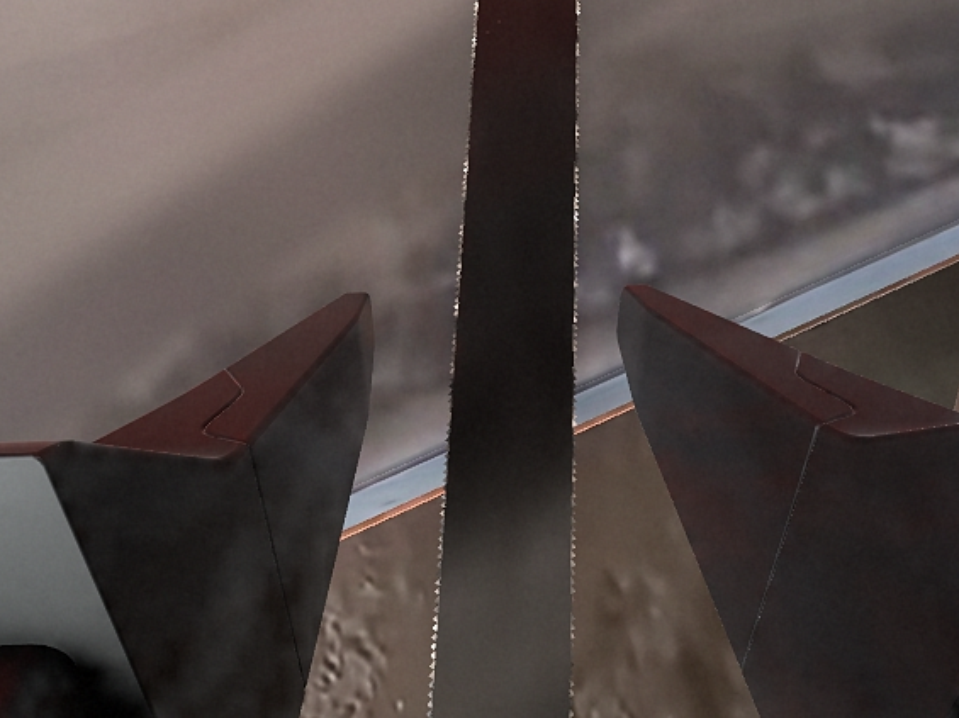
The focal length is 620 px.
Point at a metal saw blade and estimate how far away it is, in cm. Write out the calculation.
Pixel: (508, 345)
Edges: (457, 309), (577, 312)
Span in the image = √((577 - 457)² + (312 - 309)²) = 120 px
True span ≈ 2.3 cm
Depth = focal length · true span / span in the image = 620 · 2.3 / 120 = 11.9 cm
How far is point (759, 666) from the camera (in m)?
0.071
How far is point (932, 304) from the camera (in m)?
0.317
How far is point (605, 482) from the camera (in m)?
0.293
